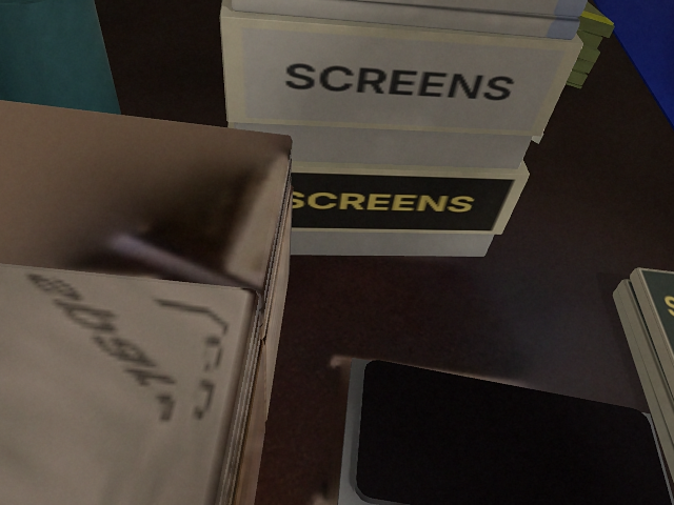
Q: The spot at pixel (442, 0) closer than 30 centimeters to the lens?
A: Yes.
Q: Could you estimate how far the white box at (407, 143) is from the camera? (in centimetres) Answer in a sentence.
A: That's 31.3 centimeters.
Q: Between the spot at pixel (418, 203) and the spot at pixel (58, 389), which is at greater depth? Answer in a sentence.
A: The farther one is the spot at pixel (418, 203).
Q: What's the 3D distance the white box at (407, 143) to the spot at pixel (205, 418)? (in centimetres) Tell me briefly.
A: Straight line: 21.0 centimeters.
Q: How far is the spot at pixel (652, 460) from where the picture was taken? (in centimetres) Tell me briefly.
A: Close to 28.8 centimeters.
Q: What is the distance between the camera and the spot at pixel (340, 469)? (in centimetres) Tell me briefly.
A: Somewhere near 28.6 centimeters.
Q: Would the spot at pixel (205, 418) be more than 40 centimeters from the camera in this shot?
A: No.
